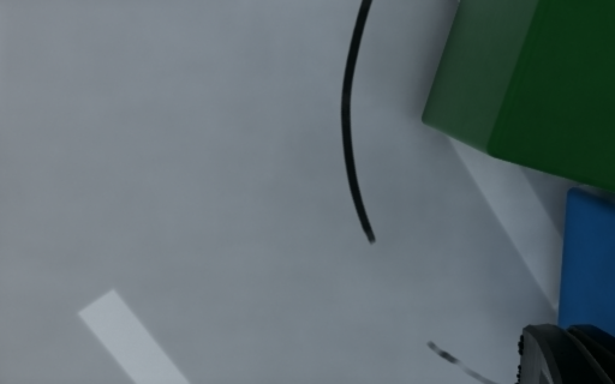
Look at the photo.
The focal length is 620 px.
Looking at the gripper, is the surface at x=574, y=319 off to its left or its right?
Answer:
It's right for the surface at x=574, y=319.
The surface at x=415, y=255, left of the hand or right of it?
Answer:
Left, I think.
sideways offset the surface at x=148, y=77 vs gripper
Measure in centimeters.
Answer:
8.3cm left, approximately.
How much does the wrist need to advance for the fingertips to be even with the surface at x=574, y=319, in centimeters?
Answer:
It's 2.7cm.
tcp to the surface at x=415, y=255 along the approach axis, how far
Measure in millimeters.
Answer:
Still 37mm.
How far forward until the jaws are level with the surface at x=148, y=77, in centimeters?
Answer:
Close to 3.7cm.
